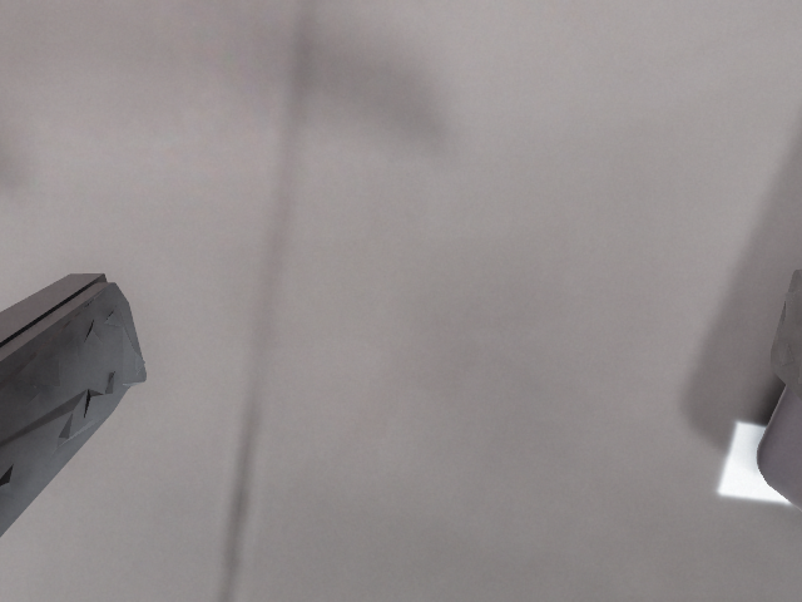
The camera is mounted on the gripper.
Input: Must the end effector translate rightward to align with pixel [100, 143]? Answer in JSON.
Output: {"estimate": false}
Input: how to center the jaws on pixel [271, 483]? left or right, up or down, how much
(in mm) Answer in JSON. Count right and up as positive.
Output: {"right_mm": -45, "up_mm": -61}
Input: Determine the lateral and vertical displacement of the end effector required to align it with pixel [4, 212] in the gripper frame. (in mm) Answer in JSON. Positive means right and up.
Output: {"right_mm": -94, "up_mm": 2}
Input: If we only count the gripper's forward direction, how far is pixel [4, 212] from the fingertips? (in mm) Answer in JSON.
Output: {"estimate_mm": 46}
